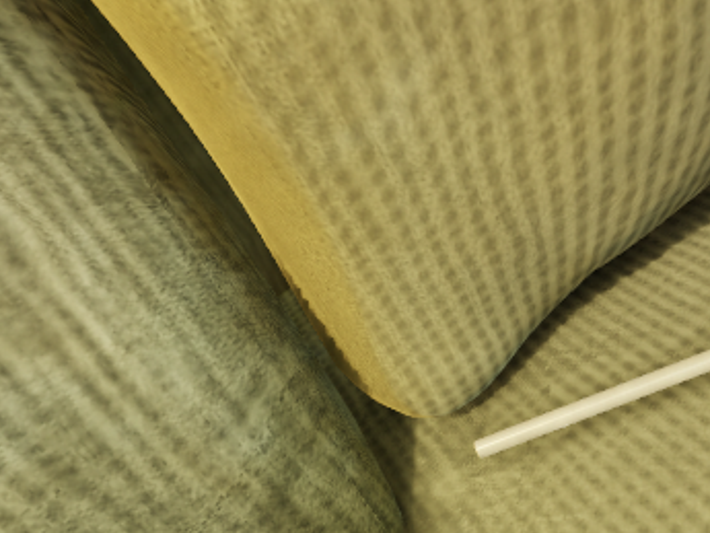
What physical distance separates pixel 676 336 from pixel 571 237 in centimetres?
6.2

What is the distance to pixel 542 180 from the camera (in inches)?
5.00

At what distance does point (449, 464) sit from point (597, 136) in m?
0.115

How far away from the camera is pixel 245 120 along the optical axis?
0.115 metres

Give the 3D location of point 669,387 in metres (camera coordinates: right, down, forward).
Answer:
(0.101, 0.039, 0.156)

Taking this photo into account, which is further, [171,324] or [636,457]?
[636,457]

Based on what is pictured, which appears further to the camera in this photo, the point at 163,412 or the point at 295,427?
the point at 295,427

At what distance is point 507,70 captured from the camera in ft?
0.355

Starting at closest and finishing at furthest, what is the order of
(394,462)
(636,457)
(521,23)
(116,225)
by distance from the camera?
(521,23) → (116,225) → (636,457) → (394,462)

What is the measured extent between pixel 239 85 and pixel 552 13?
62mm

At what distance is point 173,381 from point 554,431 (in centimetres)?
12.1

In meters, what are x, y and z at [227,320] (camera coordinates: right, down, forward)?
(-0.032, 0.014, 0.133)

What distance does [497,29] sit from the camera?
4.06 inches

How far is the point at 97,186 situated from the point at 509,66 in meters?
0.094

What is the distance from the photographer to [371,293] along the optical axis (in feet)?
0.469

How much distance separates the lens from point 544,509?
149mm

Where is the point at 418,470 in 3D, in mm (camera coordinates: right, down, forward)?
(23, 73, 177)

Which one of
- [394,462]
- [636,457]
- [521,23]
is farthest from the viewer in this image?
[394,462]

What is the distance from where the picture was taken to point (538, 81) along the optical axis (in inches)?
4.34

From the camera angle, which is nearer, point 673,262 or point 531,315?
point 531,315

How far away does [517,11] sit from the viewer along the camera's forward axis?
10.1 cm

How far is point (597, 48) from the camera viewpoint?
0.350ft

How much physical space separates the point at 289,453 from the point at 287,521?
17 mm
